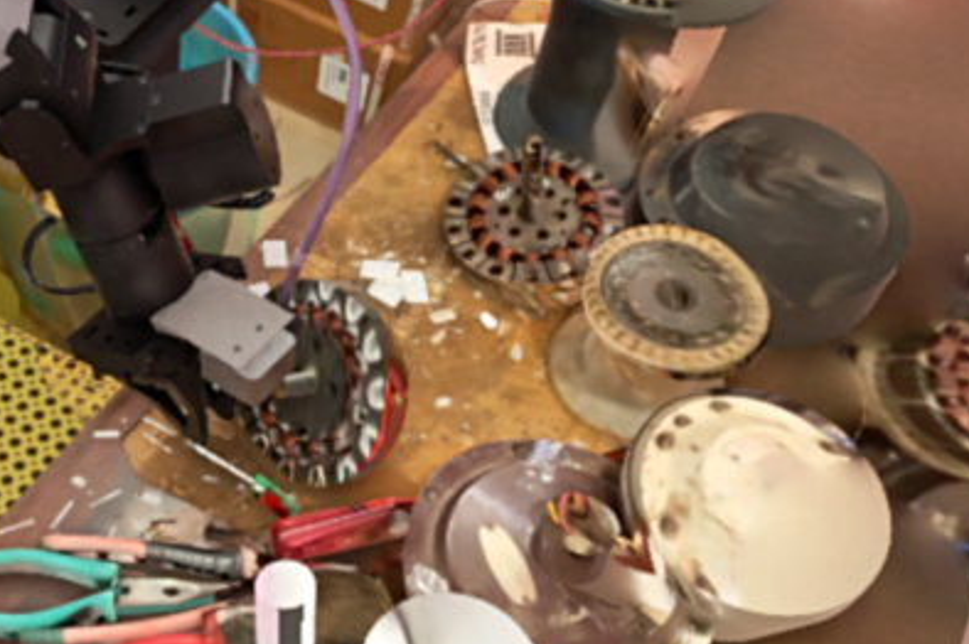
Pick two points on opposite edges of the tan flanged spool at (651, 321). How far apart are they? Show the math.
True size ≈ 15.2 cm
Edges: (551, 388), (742, 261)
Apparent size = √((742 - 551)² + (388 - 261)²) = 229 px
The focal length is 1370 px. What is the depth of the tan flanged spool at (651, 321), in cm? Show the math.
Distance from the camera = focal length · true size / apparent size = 1370 · 15.2 / 229 = 90.9 cm
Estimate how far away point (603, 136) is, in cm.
105.6
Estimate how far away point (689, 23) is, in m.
0.933
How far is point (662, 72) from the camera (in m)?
0.996
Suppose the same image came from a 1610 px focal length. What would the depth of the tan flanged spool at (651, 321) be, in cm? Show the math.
Distance from the camera = focal length · true size / apparent size = 1610 · 15.2 / 229 = 106.9 cm
